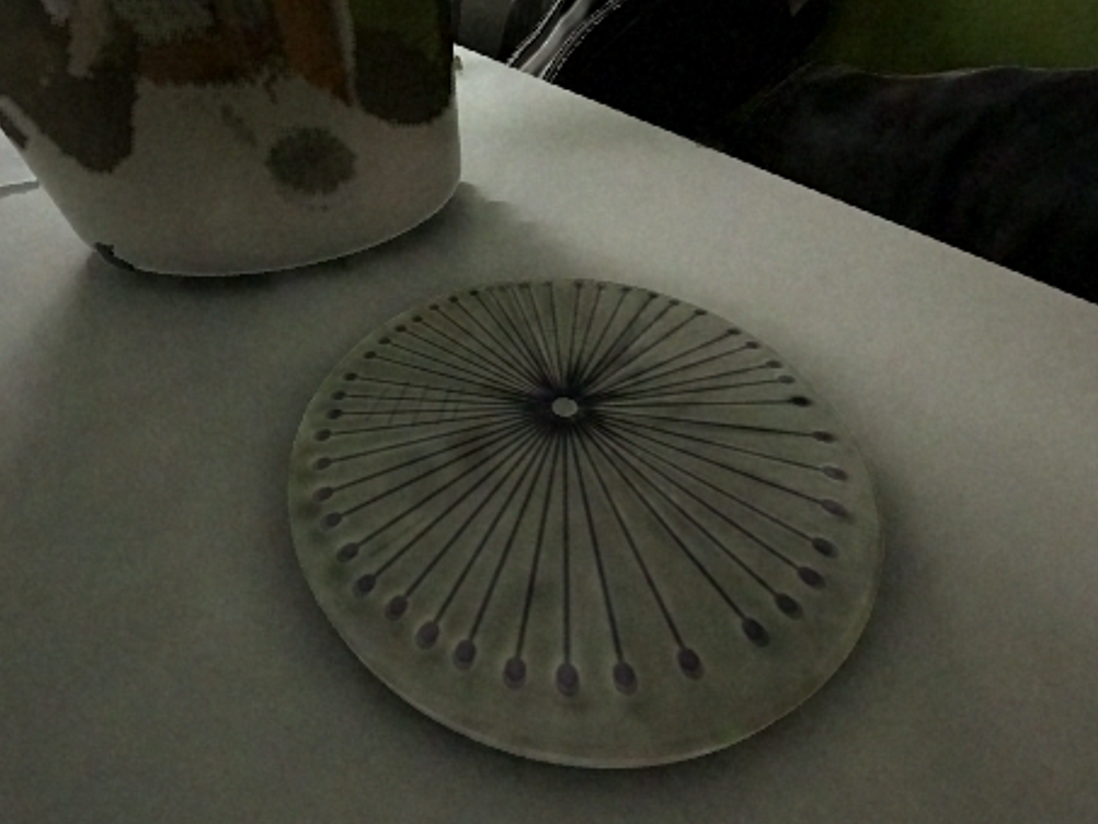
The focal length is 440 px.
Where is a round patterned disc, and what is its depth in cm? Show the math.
Position in the image: (626, 551)
Opposite edges: (298, 427), (869, 617)
Apparent size = √((869 - 298)² + (617 - 427)²) = 602 px
Physical size ≈ 9.3 cm
Depth = focal length · physical size / apparent size = 440 · 9.3 / 602 = 6.8 cm
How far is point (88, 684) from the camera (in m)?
0.06
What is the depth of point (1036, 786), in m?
0.05
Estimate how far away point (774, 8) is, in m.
0.64
